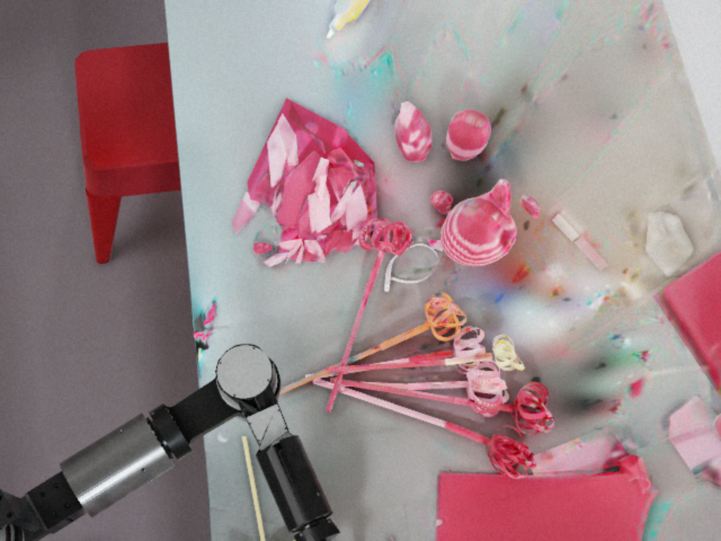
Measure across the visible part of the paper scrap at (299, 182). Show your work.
Actual span ≈ 12.6 cm
Endpoints: (289, 227), (306, 156)
Apparent span = √((306 - 289)² + (227 - 156)²) = 73 px
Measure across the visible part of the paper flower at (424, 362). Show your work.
Actual span ≈ 26.5 cm
Endpoints: (329, 371), (492, 357)
Apparent span = √((492 - 329)² + (371 - 357)²) = 164 px
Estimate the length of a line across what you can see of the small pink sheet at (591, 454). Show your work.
Actual span ≈ 14.6 cm
Endpoints: (540, 475), (620, 444)
Apparent span = √((620 - 540)² + (475 - 444)²) = 86 px
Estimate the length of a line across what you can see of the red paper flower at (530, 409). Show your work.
Actual span ≈ 7.4 cm
Endpoints: (518, 394), (547, 431)
Apparent span = √((547 - 518)² + (431 - 394)²) = 47 px
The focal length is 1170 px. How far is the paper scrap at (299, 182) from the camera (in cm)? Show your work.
Depth = focal length × actual span / apparent span = 1170 × 12.6 / 73 = 201.9 cm
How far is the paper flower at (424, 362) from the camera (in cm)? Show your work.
Depth = focal length × actual span / apparent span = 1170 × 26.5 / 164 = 189.1 cm
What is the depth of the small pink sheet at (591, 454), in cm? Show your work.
Depth = focal length × actual span / apparent span = 1170 × 14.6 / 86 = 198.6 cm
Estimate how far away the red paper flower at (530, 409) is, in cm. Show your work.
Depth = focal length × actual span / apparent span = 1170 × 7.4 / 47 = 184.2 cm
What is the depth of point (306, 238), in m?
1.977
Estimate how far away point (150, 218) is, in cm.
276.5
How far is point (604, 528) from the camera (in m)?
1.864
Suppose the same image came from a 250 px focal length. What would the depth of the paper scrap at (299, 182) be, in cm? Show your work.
Depth = focal length × actual span / apparent span = 250 × 12.6 / 73 = 43.2 cm
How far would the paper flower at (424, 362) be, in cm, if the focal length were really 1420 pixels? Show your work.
Depth = focal length × actual span / apparent span = 1420 × 26.5 / 164 = 229.5 cm
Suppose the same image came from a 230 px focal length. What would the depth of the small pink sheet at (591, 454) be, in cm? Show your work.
Depth = focal length × actual span / apparent span = 230 × 14.6 / 86 = 39.0 cm
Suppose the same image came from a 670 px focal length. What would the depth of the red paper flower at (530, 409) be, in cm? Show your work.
Depth = focal length × actual span / apparent span = 670 × 7.4 / 47 = 105.5 cm
